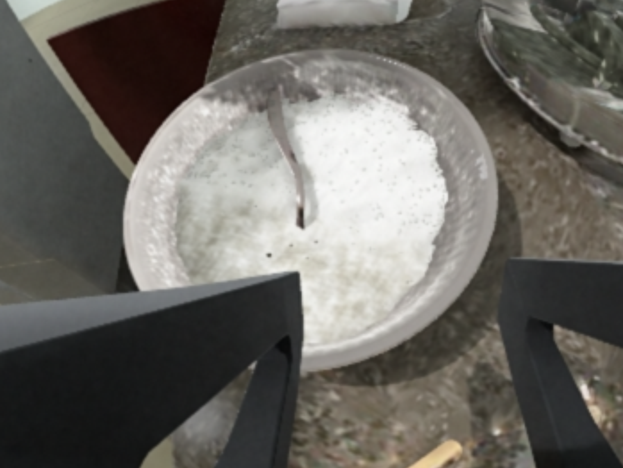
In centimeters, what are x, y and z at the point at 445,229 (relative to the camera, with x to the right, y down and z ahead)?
(6.8, -0.3, 19.4)

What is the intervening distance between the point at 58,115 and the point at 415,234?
391 millimetres

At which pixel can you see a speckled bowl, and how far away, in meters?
[375,70], 0.218 meters

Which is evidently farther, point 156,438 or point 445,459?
point 445,459

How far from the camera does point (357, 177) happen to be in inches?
8.72

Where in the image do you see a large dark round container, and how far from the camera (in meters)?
[557, 36], 0.202 meters

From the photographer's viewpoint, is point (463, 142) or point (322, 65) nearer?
point (463, 142)

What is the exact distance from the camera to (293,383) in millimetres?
68

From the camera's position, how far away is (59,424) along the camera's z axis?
0.016m

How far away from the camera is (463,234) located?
172 mm

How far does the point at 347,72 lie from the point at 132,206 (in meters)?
0.143

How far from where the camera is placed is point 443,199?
201 millimetres

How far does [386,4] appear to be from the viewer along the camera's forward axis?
30.4 centimetres

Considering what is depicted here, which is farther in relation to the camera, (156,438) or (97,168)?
(97,168)

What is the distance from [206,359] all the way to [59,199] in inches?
16.72

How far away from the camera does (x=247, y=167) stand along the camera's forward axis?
232 mm

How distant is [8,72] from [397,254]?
1.247 ft

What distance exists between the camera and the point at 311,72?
232mm

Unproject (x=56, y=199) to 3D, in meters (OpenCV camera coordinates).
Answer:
(-0.269, -0.038, 0.361)
